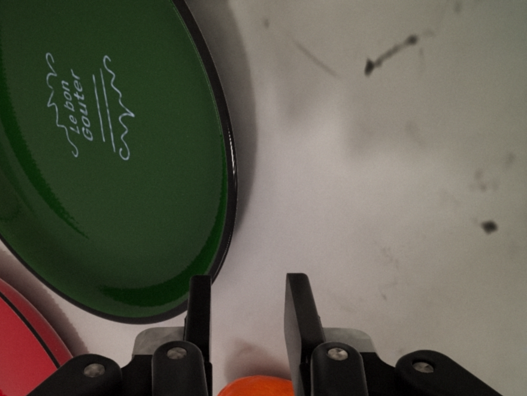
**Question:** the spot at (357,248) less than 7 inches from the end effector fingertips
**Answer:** Yes

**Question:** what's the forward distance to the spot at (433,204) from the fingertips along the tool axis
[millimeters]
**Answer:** Still 51 millimeters.

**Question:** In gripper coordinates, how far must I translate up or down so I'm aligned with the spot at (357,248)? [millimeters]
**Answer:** Go 17 millimeters down.

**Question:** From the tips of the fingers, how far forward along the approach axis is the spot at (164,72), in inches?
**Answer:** Looks like 4.9 inches.

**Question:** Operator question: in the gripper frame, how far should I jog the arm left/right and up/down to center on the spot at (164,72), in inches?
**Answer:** To center the spot at (164,72) on the tool axis, the gripper moves 1.4 inches to the left and 1.8 inches up.

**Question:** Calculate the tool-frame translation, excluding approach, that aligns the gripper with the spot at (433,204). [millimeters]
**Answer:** The gripper should go 72 millimeters to the right and 11 millimeters up.

